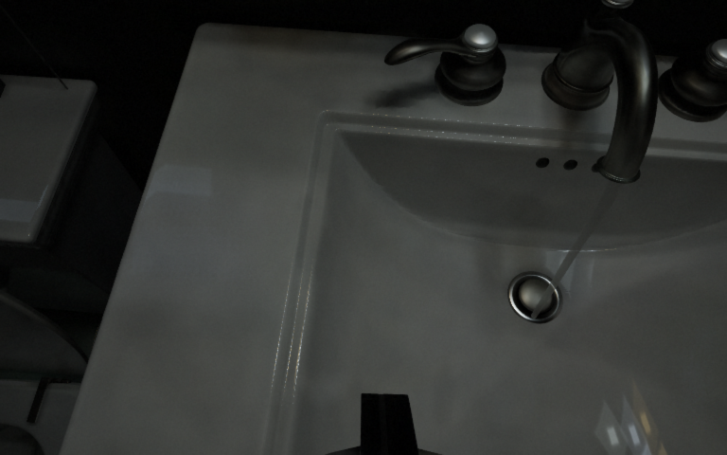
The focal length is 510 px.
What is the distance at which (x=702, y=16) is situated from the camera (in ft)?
1.49

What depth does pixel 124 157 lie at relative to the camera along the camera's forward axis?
0.80 metres

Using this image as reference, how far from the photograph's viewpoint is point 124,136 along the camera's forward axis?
2.430 ft

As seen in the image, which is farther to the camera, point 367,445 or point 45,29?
point 45,29

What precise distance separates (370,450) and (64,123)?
0.60 m

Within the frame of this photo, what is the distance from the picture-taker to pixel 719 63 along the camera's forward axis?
0.42 m

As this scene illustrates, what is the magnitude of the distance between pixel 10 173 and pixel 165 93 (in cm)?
19.4

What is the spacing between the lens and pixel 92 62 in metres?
0.60

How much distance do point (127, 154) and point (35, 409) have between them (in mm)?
437

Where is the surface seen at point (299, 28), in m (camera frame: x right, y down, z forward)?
(-0.065, -0.203, 0.521)

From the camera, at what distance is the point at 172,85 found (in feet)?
2.05

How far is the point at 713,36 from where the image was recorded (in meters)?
0.47

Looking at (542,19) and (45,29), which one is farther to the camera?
(45,29)

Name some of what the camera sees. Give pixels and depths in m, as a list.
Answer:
- running water [581, 240]: 0.433 m
- faucet handle [478, 35]: 0.429 m

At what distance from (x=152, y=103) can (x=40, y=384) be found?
1.707 ft

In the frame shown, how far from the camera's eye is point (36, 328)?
684 millimetres

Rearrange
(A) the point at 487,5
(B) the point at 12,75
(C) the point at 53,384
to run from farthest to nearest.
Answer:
(C) the point at 53,384 > (B) the point at 12,75 > (A) the point at 487,5

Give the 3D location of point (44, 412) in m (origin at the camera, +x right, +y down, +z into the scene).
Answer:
(-0.517, 0.300, 0.826)
